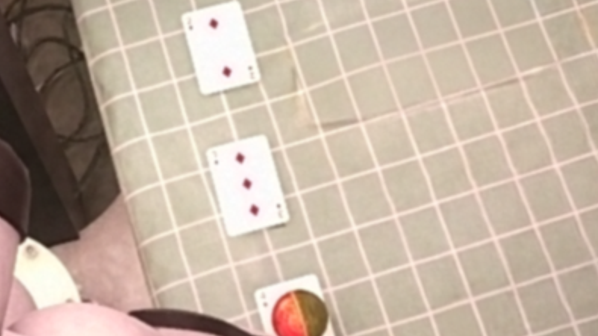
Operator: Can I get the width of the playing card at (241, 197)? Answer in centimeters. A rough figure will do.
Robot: 6
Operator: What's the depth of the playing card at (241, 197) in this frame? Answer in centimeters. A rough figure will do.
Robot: 143
